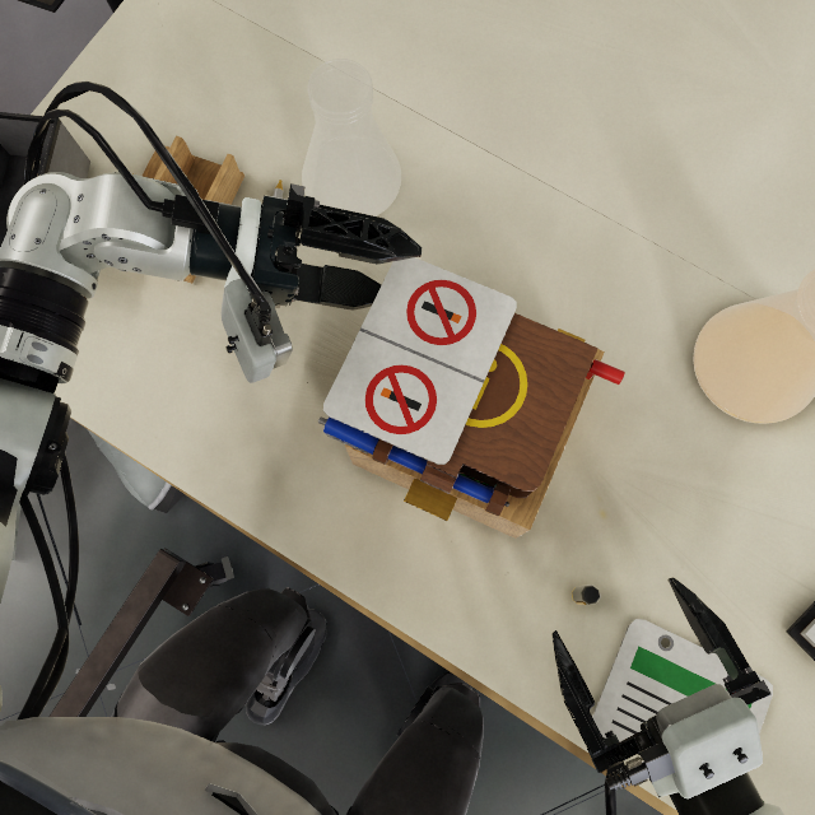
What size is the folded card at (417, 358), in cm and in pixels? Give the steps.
Actual size ≈ 12.7 cm
Opposite edges: (382, 440), (455, 274)
Apparent size = sqrt((455 - 382)^2 + (440 - 274)^2) = 181 px
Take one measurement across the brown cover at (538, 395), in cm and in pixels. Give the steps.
Actual size ≈ 11.8 cm
Opposite edges: (487, 485), (573, 337)
Apparent size = sqrt((573 - 487)^2 + (485 - 337)^2) = 171 px
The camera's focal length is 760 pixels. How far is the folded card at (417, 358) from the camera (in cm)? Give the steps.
Distance = focal length * actual size / apparent size = 760 * 12.7 / 181 = 53.3 cm
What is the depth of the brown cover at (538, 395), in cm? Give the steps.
Distance = focal length * actual size / apparent size = 760 * 11.8 / 171 = 52.4 cm
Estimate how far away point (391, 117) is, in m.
0.703
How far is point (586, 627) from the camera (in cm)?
59.2
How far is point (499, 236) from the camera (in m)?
0.673
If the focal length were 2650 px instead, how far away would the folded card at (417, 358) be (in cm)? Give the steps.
Distance = focal length * actual size / apparent size = 2650 * 12.7 / 181 = 185.9 cm
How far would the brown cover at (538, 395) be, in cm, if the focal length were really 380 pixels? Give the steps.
Distance = focal length * actual size / apparent size = 380 * 11.8 / 171 = 26.2 cm
